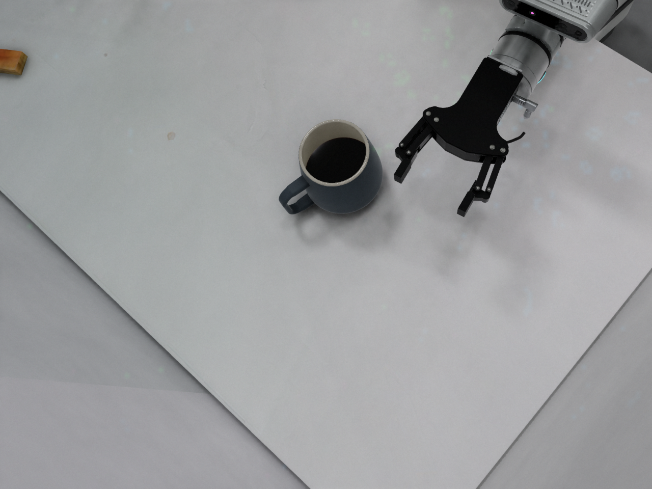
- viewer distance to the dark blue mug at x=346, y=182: 68.7 cm
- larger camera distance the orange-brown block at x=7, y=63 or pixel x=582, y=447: The orange-brown block at x=7, y=63
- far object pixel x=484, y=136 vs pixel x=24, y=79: Pixel x=24, y=79
